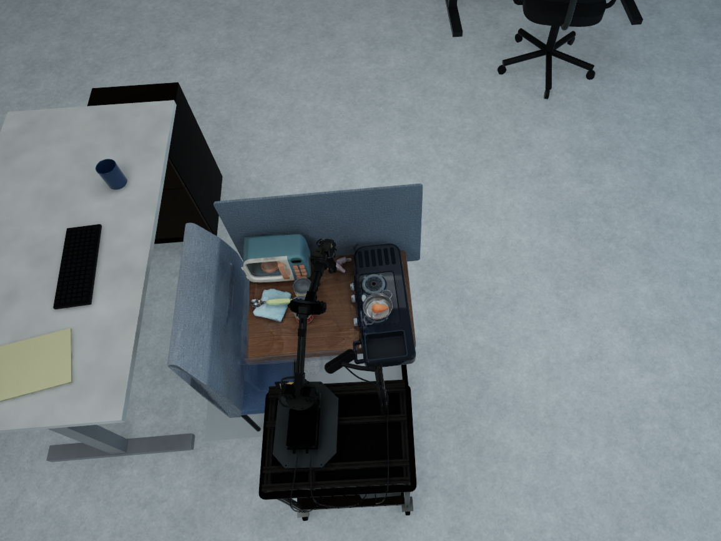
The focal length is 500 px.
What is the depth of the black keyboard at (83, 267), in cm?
187.5
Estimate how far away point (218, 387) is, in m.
1.66
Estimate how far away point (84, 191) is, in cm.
203.4
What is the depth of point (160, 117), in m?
2.21
